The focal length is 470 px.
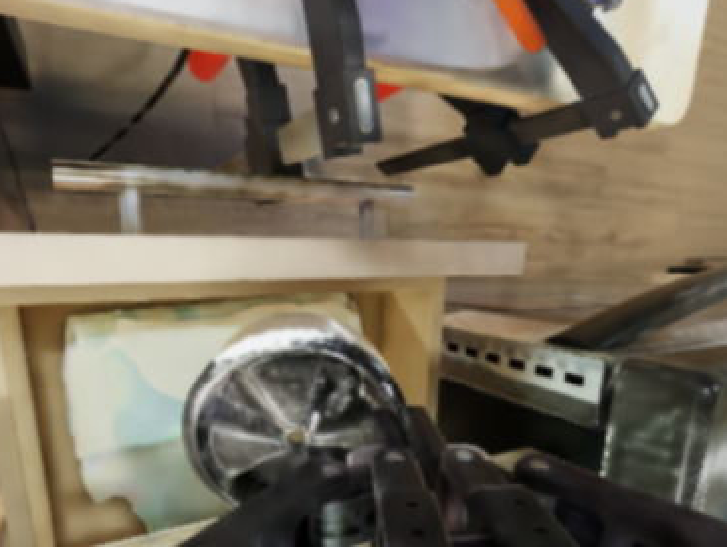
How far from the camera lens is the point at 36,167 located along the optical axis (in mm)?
838

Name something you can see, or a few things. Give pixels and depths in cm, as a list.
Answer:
- drawer (30, 316): 23.7 cm

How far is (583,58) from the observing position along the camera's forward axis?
28.2 cm

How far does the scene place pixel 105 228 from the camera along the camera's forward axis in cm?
89.1

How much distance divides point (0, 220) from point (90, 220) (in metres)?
0.14

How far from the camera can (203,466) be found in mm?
152

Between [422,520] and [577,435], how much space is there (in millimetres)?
217

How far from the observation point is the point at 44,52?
0.85 metres

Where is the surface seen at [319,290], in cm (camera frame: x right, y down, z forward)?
(-2.8, 1.6, 26.3)

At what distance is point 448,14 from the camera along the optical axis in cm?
26.0

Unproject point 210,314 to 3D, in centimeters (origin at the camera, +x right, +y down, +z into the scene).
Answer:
(-9.5, 3.0, 27.4)

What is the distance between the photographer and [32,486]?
20.1 centimetres

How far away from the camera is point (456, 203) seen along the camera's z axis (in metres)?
1.32
